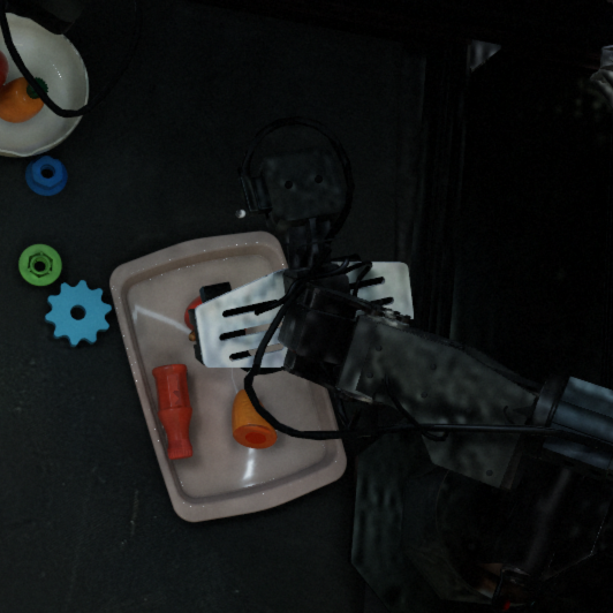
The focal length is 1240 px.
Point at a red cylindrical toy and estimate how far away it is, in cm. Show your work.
Location: (171, 417)
Edge pixels: (169, 365), (180, 458)
Size in the image = sqrt((180 - 169)**2 + (458 - 365)**2) = 94 px
Actual size ~ 7.4 cm
Distance from the camera = focal length * actual size / size in the image = 1240 * 7.4 / 94 = 97.6 cm
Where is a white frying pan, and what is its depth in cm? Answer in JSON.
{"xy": [4, 134], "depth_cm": 102.5}
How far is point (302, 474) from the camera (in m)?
1.008
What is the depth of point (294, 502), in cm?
101.1
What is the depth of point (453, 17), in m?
1.117
